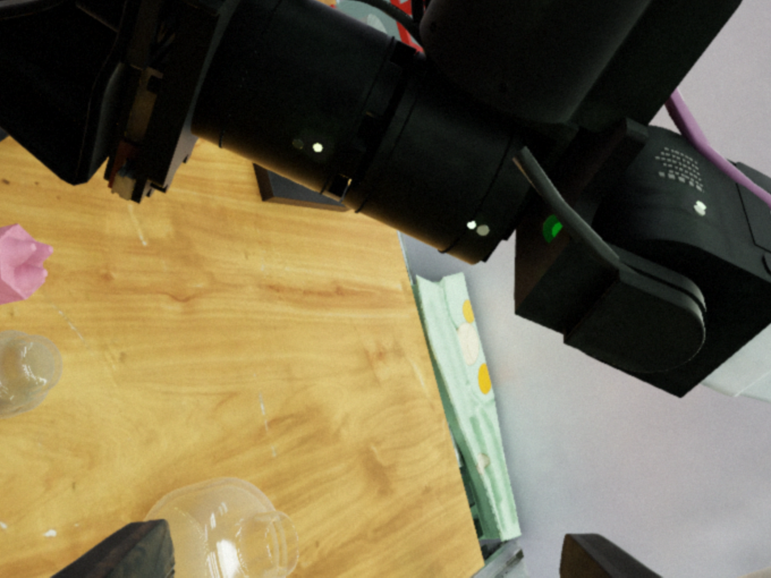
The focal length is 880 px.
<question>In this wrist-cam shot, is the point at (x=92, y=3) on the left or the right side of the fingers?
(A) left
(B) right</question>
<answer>(A) left</answer>
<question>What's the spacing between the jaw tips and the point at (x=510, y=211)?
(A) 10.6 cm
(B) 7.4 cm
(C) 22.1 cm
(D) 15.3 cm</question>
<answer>(D) 15.3 cm</answer>
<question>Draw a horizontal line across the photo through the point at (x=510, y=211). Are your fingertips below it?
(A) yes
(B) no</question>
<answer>(A) yes</answer>
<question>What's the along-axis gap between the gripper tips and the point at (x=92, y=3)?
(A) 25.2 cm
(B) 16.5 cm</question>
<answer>(B) 16.5 cm</answer>
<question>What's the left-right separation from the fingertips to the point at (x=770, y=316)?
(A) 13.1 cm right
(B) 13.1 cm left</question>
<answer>(A) 13.1 cm right</answer>
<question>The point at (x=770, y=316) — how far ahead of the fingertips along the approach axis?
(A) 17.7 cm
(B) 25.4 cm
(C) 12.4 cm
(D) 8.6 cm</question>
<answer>(C) 12.4 cm</answer>
